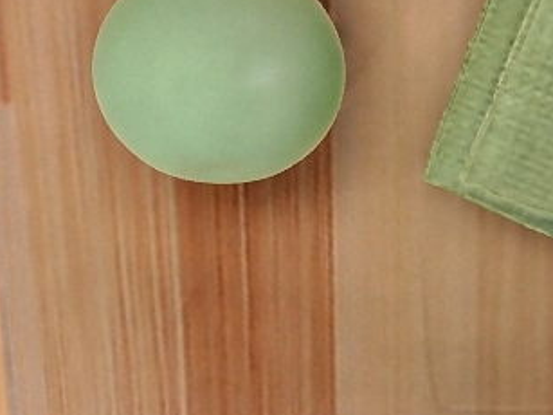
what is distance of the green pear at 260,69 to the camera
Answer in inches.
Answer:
5.5 inches.
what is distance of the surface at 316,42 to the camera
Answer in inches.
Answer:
5.7 inches.
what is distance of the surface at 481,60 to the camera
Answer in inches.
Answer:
6.8 inches.
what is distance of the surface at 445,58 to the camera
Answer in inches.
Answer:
7.0 inches.
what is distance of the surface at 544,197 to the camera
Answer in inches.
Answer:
6.9 inches.
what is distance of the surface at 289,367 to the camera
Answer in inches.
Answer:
7.6 inches.
